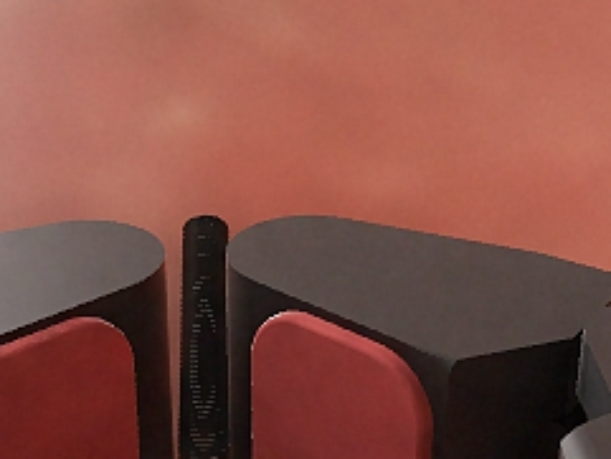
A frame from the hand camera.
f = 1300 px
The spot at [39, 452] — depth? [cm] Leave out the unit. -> 17.3
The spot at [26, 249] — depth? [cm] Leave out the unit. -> 18.8
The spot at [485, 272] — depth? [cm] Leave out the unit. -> 18.3
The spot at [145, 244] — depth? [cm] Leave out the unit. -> 19.0
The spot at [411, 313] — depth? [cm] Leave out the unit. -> 17.2
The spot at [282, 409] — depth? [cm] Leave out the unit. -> 18.1
